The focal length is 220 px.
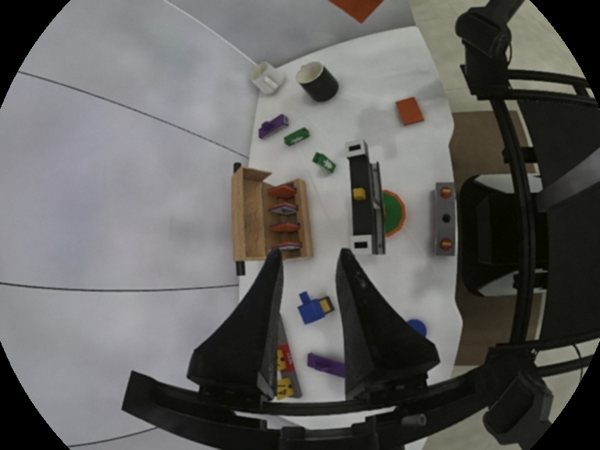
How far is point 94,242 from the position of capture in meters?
0.306

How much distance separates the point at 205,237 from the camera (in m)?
0.549

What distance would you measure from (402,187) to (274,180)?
0.346 meters

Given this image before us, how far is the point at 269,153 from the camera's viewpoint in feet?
2.093

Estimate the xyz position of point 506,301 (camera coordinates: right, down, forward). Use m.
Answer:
(0.997, 0.371, 0.690)

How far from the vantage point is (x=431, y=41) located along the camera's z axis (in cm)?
98.1

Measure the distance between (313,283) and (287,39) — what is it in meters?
0.786

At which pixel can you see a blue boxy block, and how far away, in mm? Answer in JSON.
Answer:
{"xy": [318, 305], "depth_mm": 421}

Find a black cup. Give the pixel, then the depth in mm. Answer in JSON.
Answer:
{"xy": [317, 83], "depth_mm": 486}

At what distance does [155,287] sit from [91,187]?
265 millimetres

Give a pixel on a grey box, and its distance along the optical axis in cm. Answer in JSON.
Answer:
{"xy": [444, 205], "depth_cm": 33.5}

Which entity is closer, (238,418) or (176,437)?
(238,418)

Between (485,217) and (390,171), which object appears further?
(485,217)

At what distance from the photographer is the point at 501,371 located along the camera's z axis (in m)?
0.192

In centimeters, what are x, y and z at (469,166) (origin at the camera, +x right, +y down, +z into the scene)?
(86.4, -29.7, 87.5)

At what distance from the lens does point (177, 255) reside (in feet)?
1.568

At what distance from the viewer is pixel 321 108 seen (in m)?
0.558

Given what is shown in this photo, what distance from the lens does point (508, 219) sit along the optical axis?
0.484m

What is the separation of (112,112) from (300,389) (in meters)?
0.817

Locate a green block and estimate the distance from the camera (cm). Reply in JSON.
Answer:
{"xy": [323, 162], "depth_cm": 46.8}

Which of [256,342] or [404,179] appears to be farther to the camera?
[404,179]
